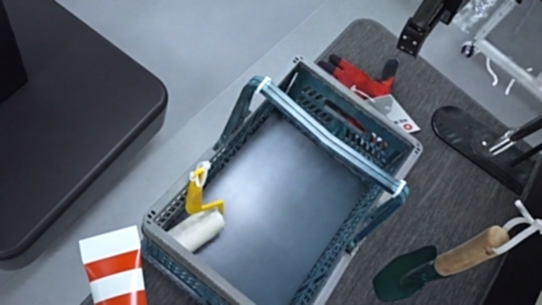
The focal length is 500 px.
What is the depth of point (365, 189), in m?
0.750
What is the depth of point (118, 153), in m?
1.194
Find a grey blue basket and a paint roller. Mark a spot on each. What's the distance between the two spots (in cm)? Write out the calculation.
Grey blue basket: at (274, 154), depth ≈ 73.7 cm
Paint roller: at (212, 222), depth ≈ 63.3 cm
Offset in the image plane ≈ 11.6 cm
Depth offset = 73.7 - 63.3 = 10.4 cm
Distance = √(offset in the image plane² + depth offset²) = √(11.6² + 10.4²) = 15.6 cm
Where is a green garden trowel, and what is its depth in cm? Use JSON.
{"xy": [407, 284], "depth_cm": 49.0}
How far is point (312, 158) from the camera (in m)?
0.751
